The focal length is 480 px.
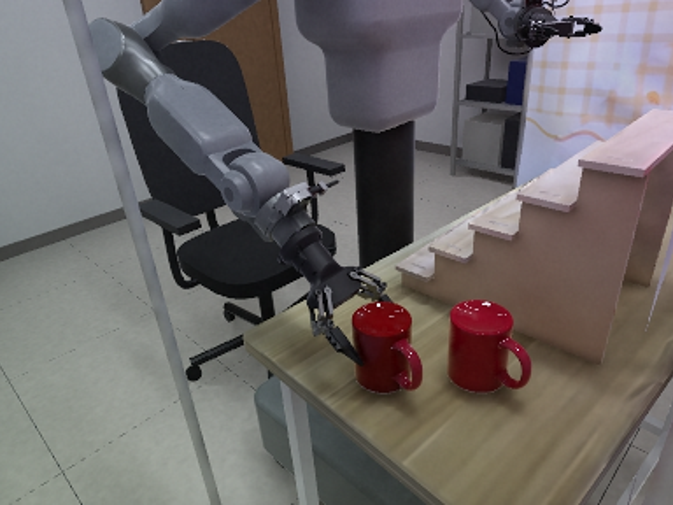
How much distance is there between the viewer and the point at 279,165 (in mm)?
711

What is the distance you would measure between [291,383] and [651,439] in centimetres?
129.4

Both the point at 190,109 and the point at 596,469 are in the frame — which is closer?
the point at 596,469

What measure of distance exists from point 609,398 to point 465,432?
0.640 feet

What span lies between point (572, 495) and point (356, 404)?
0.259 meters

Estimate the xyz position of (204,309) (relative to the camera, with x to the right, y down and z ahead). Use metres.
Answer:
(-0.602, 0.259, 2.189)

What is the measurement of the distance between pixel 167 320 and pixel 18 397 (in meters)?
1.334

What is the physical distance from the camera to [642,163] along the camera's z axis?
0.532m

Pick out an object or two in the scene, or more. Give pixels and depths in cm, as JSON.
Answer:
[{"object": "wooden tiered shelf", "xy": [575, 209], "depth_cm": 60.4}, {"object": "red mug", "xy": [391, 362], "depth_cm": 61.5}]

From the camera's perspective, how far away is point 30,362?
1.935 meters

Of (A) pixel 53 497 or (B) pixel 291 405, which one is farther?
(A) pixel 53 497

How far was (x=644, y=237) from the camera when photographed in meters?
0.793

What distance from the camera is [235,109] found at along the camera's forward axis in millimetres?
1742

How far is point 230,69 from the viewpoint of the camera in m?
1.704

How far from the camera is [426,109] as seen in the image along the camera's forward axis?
3.176 feet

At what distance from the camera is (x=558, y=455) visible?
0.542 meters

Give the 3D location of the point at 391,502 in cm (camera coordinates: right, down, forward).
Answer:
(11.8, 53.7, 103.5)

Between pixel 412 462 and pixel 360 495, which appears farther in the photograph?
pixel 360 495
